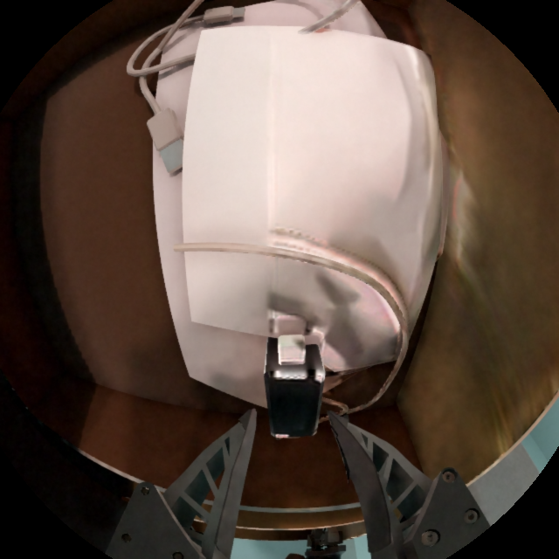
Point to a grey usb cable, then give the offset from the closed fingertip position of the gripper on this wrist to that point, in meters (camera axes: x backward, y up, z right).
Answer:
(171, 150), offset (0.023, 0.132, -0.057)

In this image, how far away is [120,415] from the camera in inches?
5.84

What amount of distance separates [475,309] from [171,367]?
205 mm

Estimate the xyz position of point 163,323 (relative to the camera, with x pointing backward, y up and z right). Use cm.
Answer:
(-13.9, -3.0, -8.0)

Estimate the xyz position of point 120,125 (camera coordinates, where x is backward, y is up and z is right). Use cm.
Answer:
(-9.1, 9.6, -9.8)

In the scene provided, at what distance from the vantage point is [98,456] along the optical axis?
100mm

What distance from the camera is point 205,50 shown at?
56 millimetres

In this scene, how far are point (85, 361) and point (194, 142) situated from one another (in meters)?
0.245

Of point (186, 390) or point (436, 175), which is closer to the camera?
point (436, 175)

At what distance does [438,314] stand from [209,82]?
173 millimetres

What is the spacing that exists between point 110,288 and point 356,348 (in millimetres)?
169

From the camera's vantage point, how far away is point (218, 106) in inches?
2.62

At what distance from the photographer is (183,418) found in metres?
0.159

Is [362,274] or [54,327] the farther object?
[54,327]

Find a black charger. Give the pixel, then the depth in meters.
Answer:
[286, 397], 0.098 meters

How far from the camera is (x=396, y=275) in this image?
93 mm

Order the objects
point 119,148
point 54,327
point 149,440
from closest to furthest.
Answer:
point 119,148 → point 149,440 → point 54,327

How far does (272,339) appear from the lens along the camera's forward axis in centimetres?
11.7

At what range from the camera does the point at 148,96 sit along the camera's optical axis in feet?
0.238
